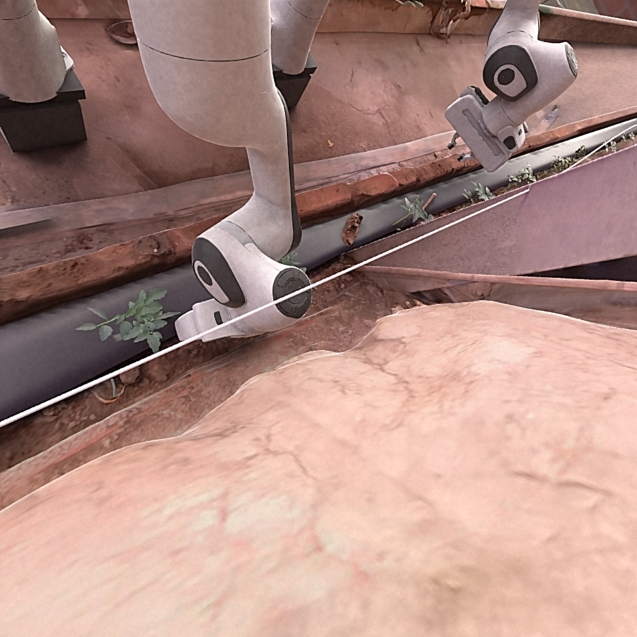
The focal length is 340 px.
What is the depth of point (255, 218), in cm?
48.2
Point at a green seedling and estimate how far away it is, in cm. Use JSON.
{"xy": [136, 308], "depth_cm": 53.6}
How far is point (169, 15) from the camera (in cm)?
23.8
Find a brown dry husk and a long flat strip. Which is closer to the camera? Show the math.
Brown dry husk: pixel (349, 231), depth: about 87.5 cm
Long flat strip: pixel (118, 216), depth: about 73.8 cm
Compare the depths: 73.8 < 87.5
Closer to the camera: long flat strip
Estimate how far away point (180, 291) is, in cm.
66.1
